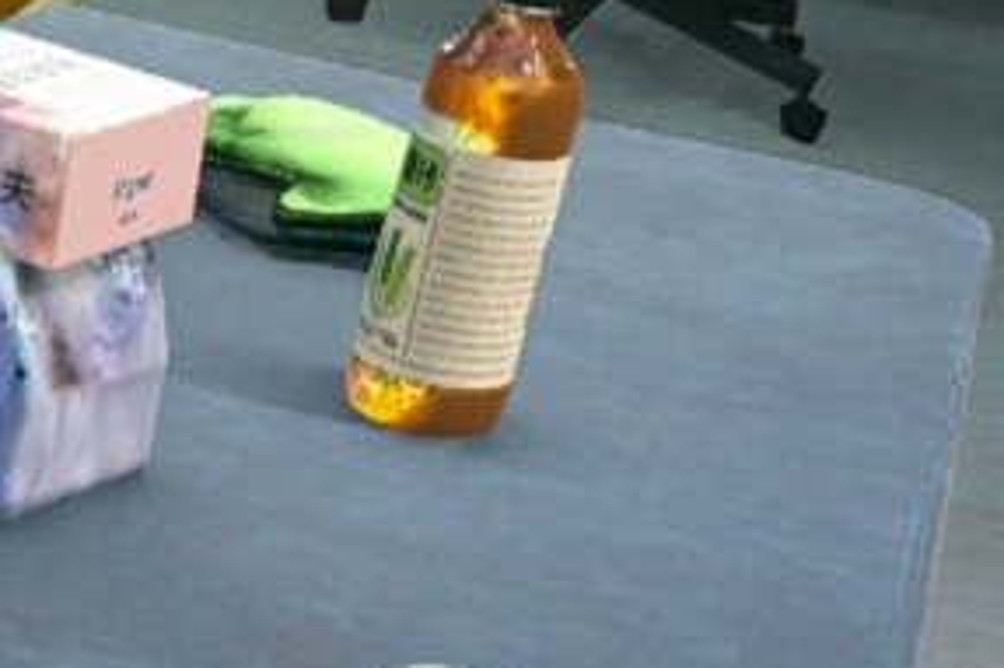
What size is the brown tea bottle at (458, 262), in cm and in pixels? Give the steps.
True size ≈ 17.3 cm
Endpoints: (415, 432), (523, 7)
Size in pixels = √((523 - 415)² + (432 - 7)²) = 439 px
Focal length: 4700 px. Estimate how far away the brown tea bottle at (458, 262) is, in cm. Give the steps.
Distance from the camera = focal length · true size / size in pixels = 4700 · 17.3 / 439 = 185.2 cm
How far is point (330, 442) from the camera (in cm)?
183.0
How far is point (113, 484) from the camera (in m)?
1.740
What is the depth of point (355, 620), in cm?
164.5
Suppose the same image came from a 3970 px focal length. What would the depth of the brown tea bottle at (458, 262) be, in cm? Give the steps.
Distance from the camera = focal length · true size / size in pixels = 3970 · 17.3 / 439 = 156.4 cm
